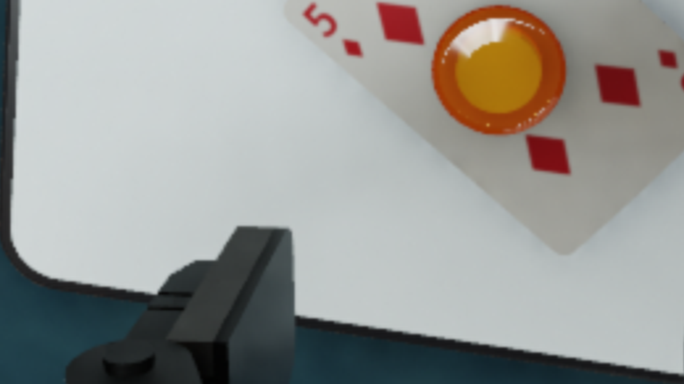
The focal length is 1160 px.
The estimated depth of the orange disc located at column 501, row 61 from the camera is 24.1 cm.
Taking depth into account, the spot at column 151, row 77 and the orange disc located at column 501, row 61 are 8.0 cm apart.
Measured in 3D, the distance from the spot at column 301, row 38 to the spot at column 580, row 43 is 6.2 cm.
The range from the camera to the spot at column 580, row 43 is 24.6 cm.
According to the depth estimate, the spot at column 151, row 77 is 26.7 cm from the camera.
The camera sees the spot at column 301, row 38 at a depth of 25.9 cm.
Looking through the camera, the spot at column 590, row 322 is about 27.5 cm away.
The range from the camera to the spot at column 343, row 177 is 26.9 cm.
